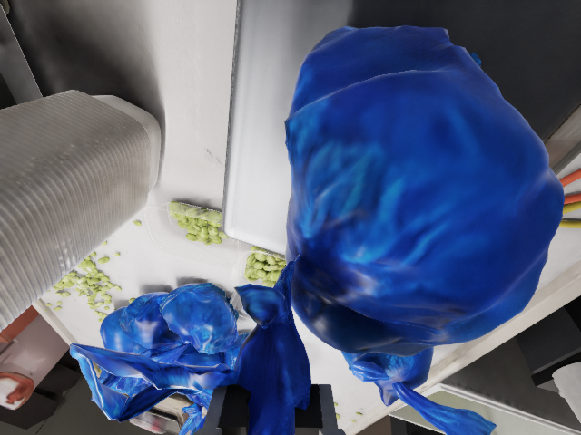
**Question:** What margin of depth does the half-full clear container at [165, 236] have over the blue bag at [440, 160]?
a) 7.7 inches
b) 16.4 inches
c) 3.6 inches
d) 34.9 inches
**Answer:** b

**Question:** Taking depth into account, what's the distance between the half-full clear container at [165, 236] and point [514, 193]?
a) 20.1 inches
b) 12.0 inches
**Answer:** a

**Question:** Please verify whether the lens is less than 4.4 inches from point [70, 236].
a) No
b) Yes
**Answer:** a

